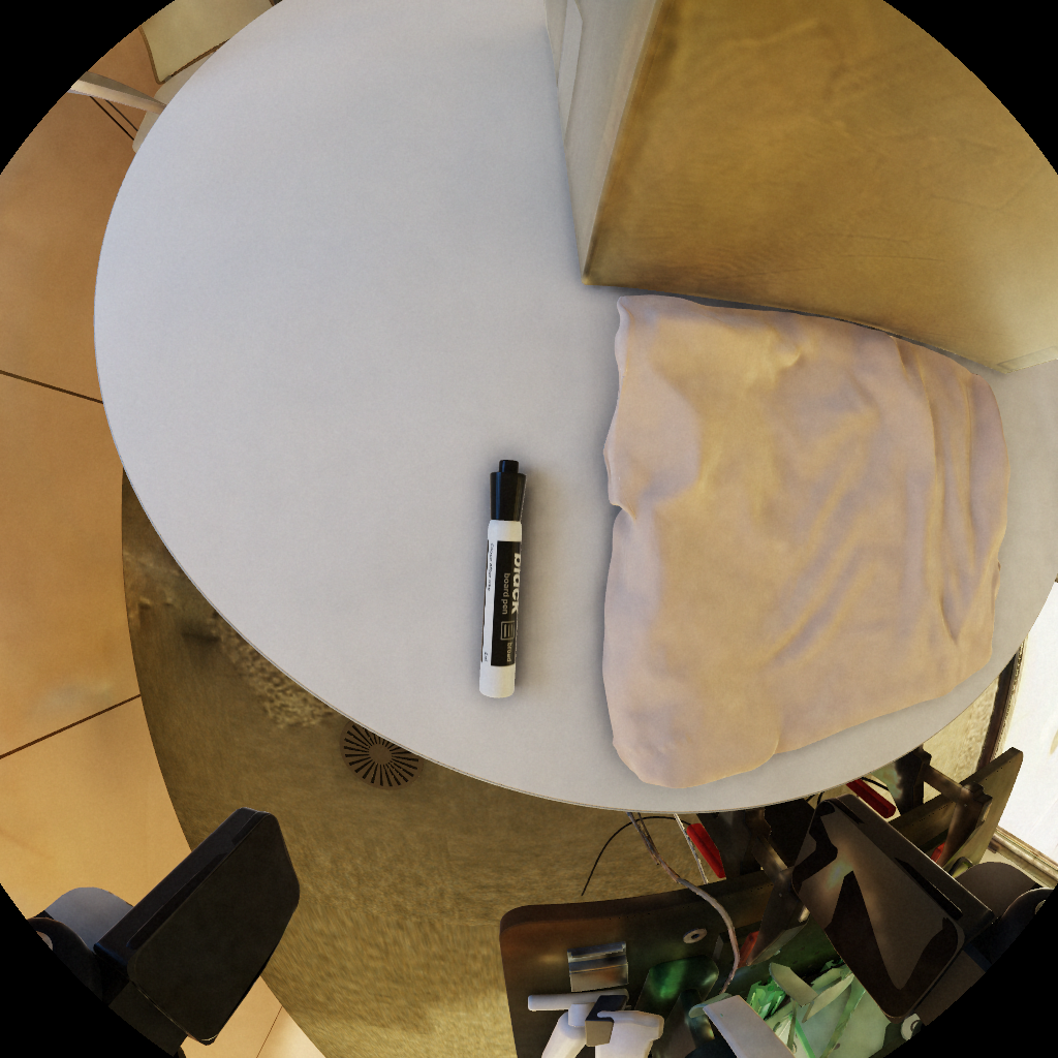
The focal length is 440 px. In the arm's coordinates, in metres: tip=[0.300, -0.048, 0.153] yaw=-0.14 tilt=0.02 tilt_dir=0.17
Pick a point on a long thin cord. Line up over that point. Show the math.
Long thin cord: at (690, 885)
Going straight down, the gripper lands at: (530, 627)
Error right in the picture ≈ 0.111 m
Error up in the picture ≈ -0.195 m
Picture right, in the arm's axes = (cos(yaw), sin(yaw)) = (cos(-0.14), sin(-0.14)) = (0.990, -0.140)
Picture up, in the arm's axes = (-sin(yaw), cos(yaw)) = (0.140, 0.990)
Move = error right × picture right + error up × picture up = 0.111 × (0.990, -0.140) + (-0.195) × (0.140, 0.990) = (0.083, -0.209) m
Target = tip + move = (0.300, -0.048) + (0.083, -0.209) = (0.383, -0.257) m
Length of the move = √(0.083² + (-0.209)²) = 0.225 m
Lined up already (within 0.02 m)? 0.225 ≥ 0.02, so no
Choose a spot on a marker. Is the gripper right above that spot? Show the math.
Marker: at (501, 534)
Going straight down, the gripper lands at: (530, 627)
Error right in the picture ≈ -0.014 m
Error up in the picture ≈ 0.051 m
Picture right, in the arm's axes = (cos(yaw), sin(yaw)) = (cos(-0.14), sin(-0.14)) = (0.990, -0.140)
Picture up, in the arm's axes = (-sin(yaw), cos(yaw)) = (0.140, 0.990)
Move = error right × picture right + error up × picture up = -0.014 × (0.990, -0.140) + 0.051 × (0.140, 0.990) = (-0.007, 0.052) m
Target = tip + move = (0.300, -0.048) + (-0.007, 0.052) = (0.293, 0.004) m
Length of the move = √((-0.007)² + 0.052²) = 0.052 m
Lined up (within 0.02 m)? 0.052 ≥ 0.02, so no
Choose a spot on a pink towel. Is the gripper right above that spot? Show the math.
Pink towel: at (786, 578)
Going straight down, the gripper lands at: (530, 627)
Error right in the picture ≈ 0.154 m
Error up in the picture ≈ 0.024 m
Picture right, in the arm's axes = (cos(yaw), sin(yaw)) = (cos(-0.14), sin(-0.14)) = (0.990, -0.140)
Picture up, in the arm's axes = (-sin(yaw), cos(yaw)) = (0.140, 0.990)
Move = error right × picture right + error up × picture up = 0.154 × (0.990, -0.140) + 0.024 × (0.140, 0.990) = (0.156, 0.002) m
Target = tip + move = (0.300, -0.048) + (0.156, 0.002) = (0.456, -0.046) m
Length of the move = √(0.156² + 0.002²) = 0.156 m
Lined up (within 0.02 m)? 0.156 ≥ 0.02, so no
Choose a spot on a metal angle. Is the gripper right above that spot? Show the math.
Metal angle: at (605, 968)
Going straight down, the gripper lands at: (530, 627)
Error right in the picture ≈ 0.055 m
Error up in the picture ≈ -0.268 m
Picture right, in the arm's axes = (cos(yaw), sin(yaw)) = (cos(-0.14), sin(-0.14)) = (0.990, -0.140)
Picture up, in the arm's axes = (-sin(yaw), cos(yaw)) = (0.140, 0.990)
Move = error right × picture right + error up × picture up = 0.055 × (0.990, -0.140) + (-0.268) × (0.140, 0.990) = (0.017, -0.273) m
Target = tip + move = (0.300, -0.048) + (0.017, -0.273) = (0.317, -0.321) m
Length of the move = √(0.017² + (-0.273)²) = 0.274 m
Lined up (within 0.02 m)? 0.274 ≥ 0.02, so no
